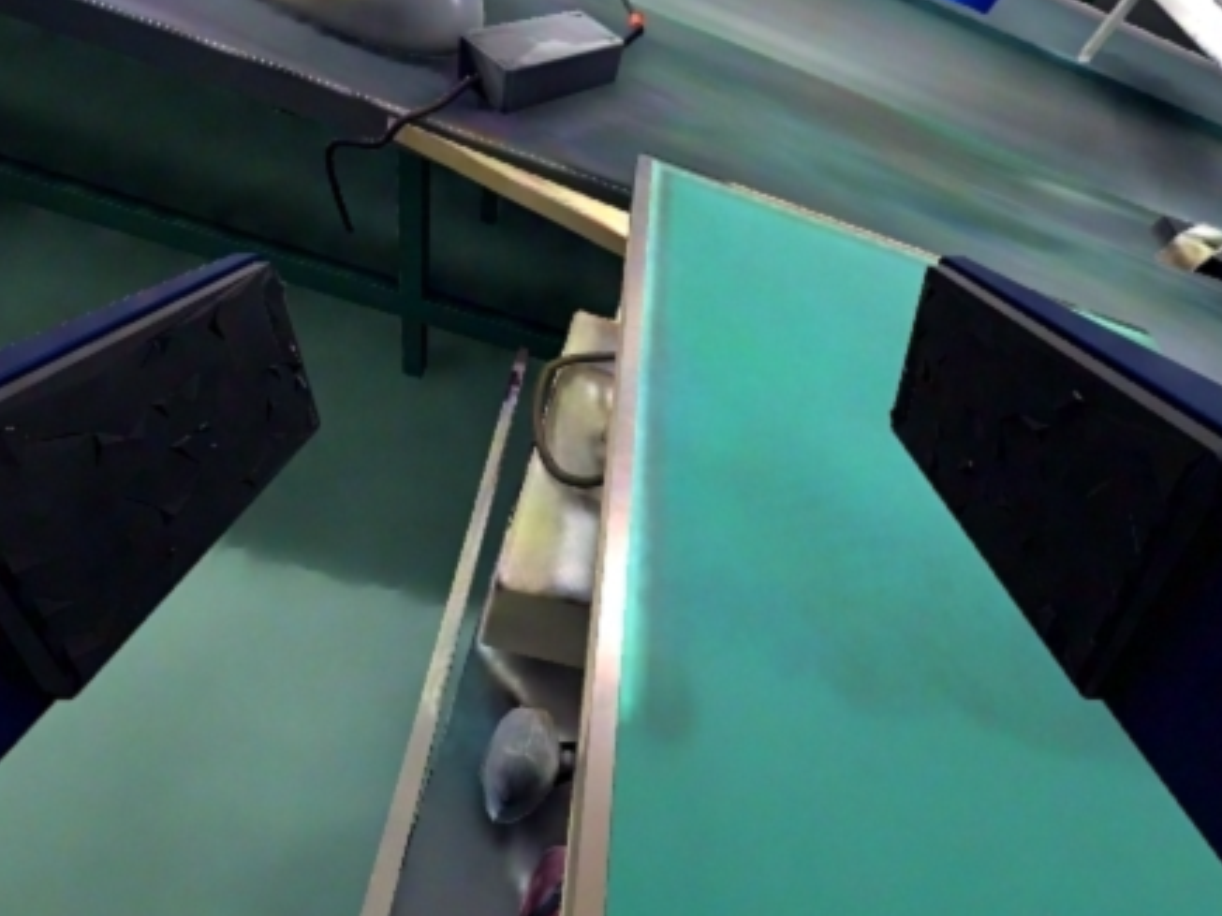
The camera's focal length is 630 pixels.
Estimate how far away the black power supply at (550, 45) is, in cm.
58.3
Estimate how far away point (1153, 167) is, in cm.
99.5
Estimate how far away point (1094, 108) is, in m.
1.08
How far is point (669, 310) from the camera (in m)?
0.38
